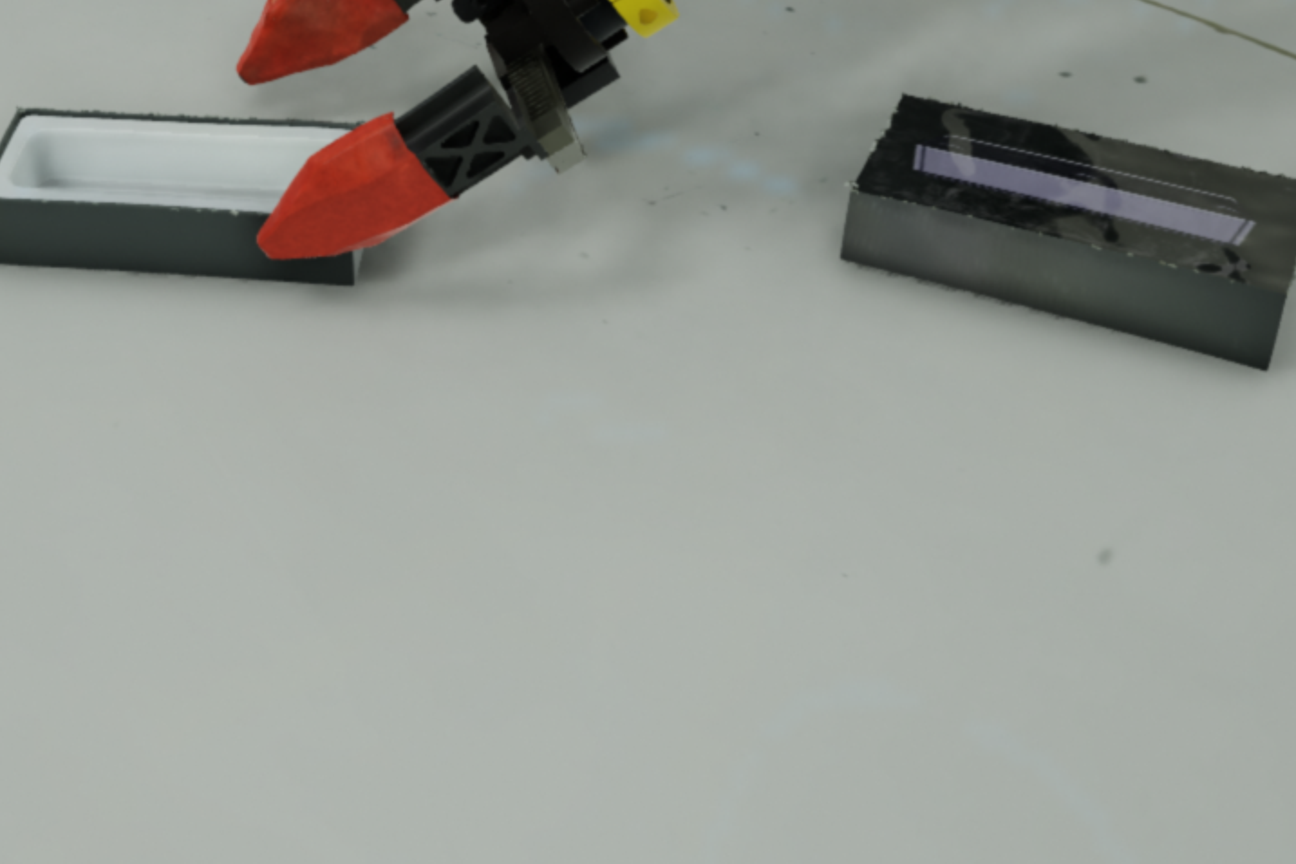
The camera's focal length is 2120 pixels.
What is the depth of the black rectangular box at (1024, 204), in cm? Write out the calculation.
Real size ≈ 11.1 cm
Opposite edges: (866, 163), (1295, 276)
Size in pixels = sqrt((1295 - 866)^2 + (276 - 163)^2) = 444 px
Depth = focal length * real size / size in pixels = 2120 * 11.1 / 444 = 53.0 cm
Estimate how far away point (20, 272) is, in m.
0.590
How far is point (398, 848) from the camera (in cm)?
42.6
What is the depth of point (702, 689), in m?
0.458
